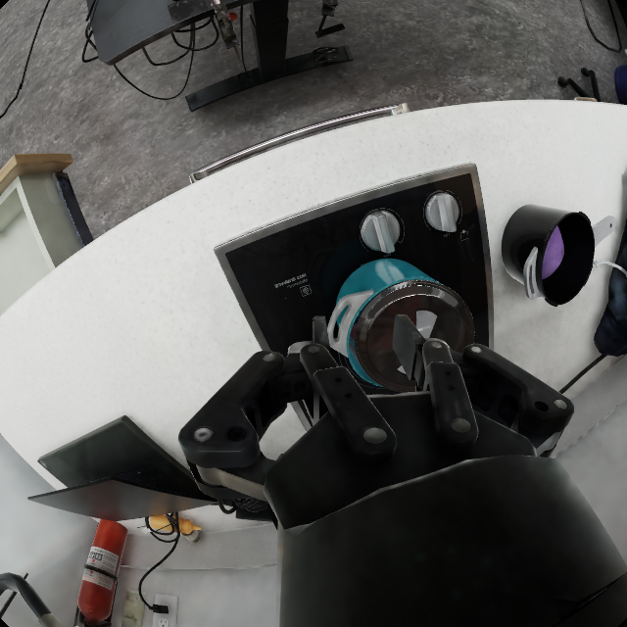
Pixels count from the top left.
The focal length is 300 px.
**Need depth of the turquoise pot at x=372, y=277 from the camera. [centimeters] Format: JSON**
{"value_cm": 26.2}

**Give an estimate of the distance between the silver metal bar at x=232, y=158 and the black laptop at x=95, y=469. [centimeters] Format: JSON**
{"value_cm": 64.2}

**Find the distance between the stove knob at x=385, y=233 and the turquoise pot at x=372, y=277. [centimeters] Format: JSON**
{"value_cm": 5.1}

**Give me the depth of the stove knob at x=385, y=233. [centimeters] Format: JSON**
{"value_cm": 27.8}

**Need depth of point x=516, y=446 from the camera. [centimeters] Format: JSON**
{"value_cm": 7.0}

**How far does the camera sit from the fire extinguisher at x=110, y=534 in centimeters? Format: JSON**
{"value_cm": 48.2}

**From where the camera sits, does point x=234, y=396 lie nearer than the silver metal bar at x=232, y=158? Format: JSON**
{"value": true}

